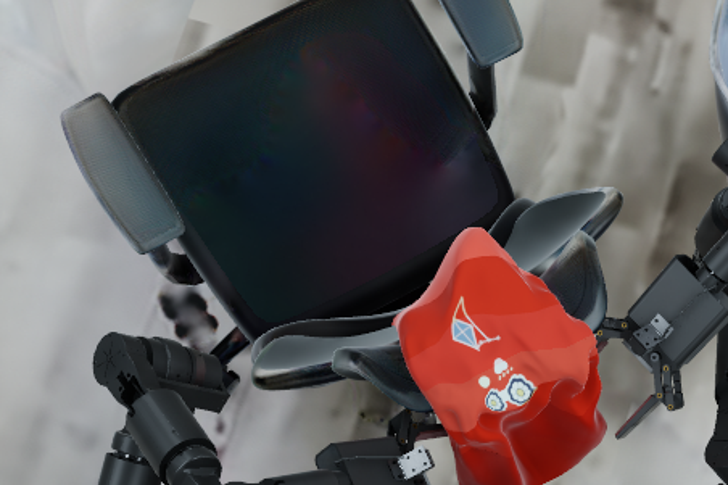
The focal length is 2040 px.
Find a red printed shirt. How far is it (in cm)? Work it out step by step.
Location: (514, 384)
Edges: (443, 425), (561, 306)
Apparent size = sqrt((561 - 443)^2 + (425 - 306)^2) = 168 px
Physical size: about 19.7 cm
Distance = focal length * physical size / apparent size = 2040 * 19.7 / 168 = 239.2 cm
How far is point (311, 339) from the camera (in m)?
2.865
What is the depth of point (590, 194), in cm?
273.3
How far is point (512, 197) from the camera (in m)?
3.142
